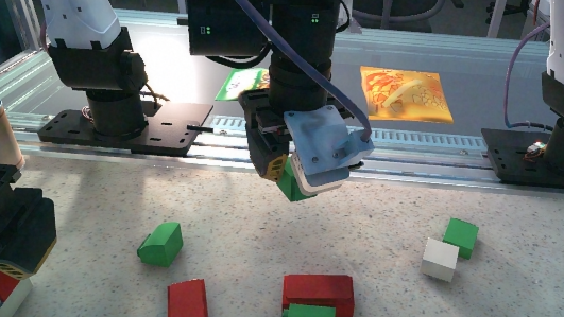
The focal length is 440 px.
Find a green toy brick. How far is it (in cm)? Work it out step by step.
Pixel: (456, 231)
Edge pixels: (445, 233), (474, 243)
Span in the image = sqrt((474 - 445)^2 + (243 - 233)^2) = 31 px
True span: about 3.2 cm
Distance = focal length * true span / span in the image = 440 * 3.2 / 31 = 45.4 cm
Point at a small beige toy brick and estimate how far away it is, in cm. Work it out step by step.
Pixel: (444, 268)
Edge pixels: (434, 277), (445, 242)
Span in the image = sqrt((445 - 434)^2 + (277 - 242)^2) = 37 px
True span: about 3.7 cm
Distance = focal length * true span / span in the image = 440 * 3.7 / 37 = 44.0 cm
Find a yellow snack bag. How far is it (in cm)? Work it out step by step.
Pixel: (380, 86)
Edge pixels: (364, 92), (444, 97)
Span in the image = sqrt((444 - 364)^2 + (97 - 92)^2) = 80 px
True span: about 13.5 cm
Distance = focal length * true span / span in the image = 440 * 13.5 / 80 = 74.2 cm
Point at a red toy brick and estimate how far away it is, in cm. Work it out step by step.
Pixel: (194, 311)
Edge pixels: (168, 315), (208, 315)
Span in the image = 208 - 168 = 40 px
True span: about 3.2 cm
Distance = focal length * true span / span in the image = 440 * 3.2 / 40 = 35.2 cm
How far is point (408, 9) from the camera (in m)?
1.89
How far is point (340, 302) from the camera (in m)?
0.39
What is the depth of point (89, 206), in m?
0.50
